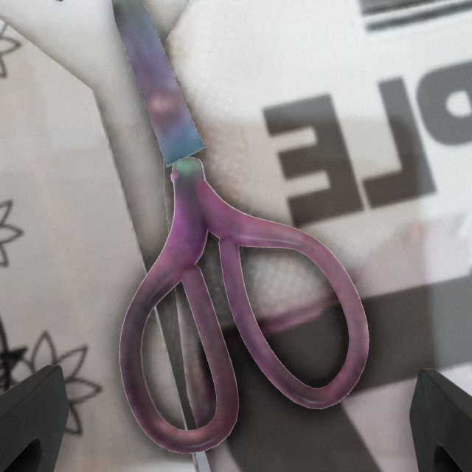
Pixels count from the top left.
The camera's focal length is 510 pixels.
Along the tool's pointing axis, how far past the tip is the purple scissors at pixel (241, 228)? Round it.
1 inch

What is the depth gap between the gripper fingertips and pixel (239, 97), along the approach direction only? Round it.
2 inches

Hey, is pixel (448, 278) within 2 inches of your fingertips right now? (yes/no)
no

